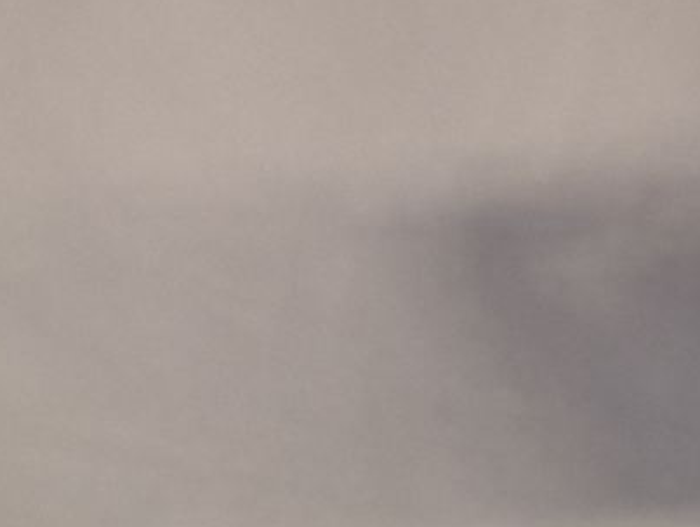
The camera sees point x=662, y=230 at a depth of 16.7 centimetres.
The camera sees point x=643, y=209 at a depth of 16.4 centimetres.
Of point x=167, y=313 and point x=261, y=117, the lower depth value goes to point x=261, y=117.
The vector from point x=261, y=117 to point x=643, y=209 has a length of 4.9 centimetres.
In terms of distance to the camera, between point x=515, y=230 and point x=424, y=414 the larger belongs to point x=424, y=414.
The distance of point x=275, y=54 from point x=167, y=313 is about 4.6 centimetres.
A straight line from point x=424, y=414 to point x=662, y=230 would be 4.7 centimetres long.
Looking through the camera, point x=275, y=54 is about 14.8 centimetres away.
